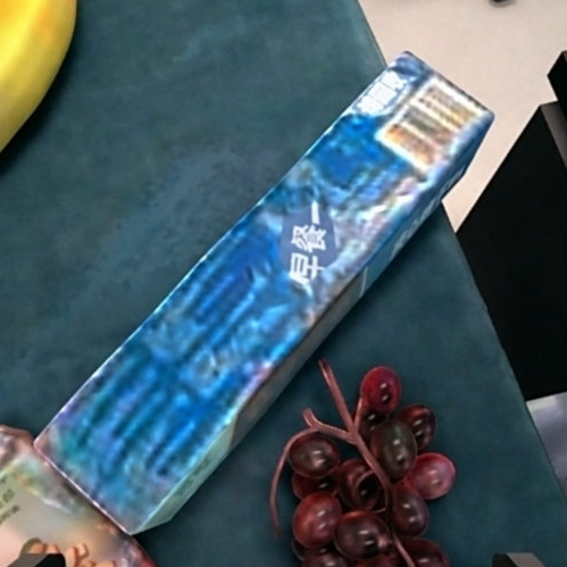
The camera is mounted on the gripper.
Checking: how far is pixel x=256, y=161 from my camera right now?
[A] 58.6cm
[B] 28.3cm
B
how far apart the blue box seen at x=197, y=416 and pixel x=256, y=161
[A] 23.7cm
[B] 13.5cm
B
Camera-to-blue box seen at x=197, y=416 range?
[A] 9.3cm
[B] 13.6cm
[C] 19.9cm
C
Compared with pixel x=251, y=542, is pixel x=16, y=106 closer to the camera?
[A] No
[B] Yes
A
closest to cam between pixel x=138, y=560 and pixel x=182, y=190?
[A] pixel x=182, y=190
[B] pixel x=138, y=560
B
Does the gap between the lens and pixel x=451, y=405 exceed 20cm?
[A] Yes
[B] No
A
